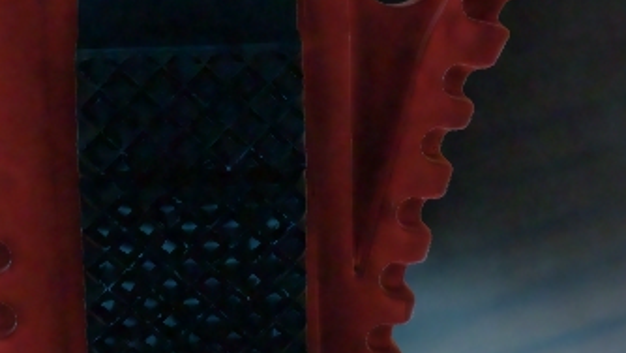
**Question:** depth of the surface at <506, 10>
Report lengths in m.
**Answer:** 0.131 m.

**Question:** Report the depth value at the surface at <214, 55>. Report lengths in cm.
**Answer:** 7.6 cm.

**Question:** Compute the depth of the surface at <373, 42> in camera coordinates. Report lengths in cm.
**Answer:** 8.4 cm.

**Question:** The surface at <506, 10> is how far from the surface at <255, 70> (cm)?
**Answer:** 6.0 cm.

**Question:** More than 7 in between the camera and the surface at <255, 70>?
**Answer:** No.

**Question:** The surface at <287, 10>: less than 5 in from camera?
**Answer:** Yes.

